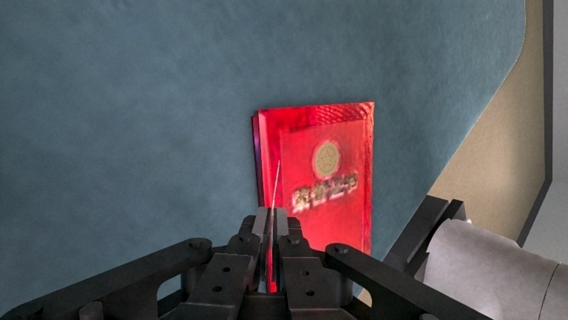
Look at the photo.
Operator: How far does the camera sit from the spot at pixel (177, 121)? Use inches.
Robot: approx. 7.9 in
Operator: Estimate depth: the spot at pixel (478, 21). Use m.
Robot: approx. 0.448 m
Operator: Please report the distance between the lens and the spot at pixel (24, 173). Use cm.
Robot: approx. 15.6 cm
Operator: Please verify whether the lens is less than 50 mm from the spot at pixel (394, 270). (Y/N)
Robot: N
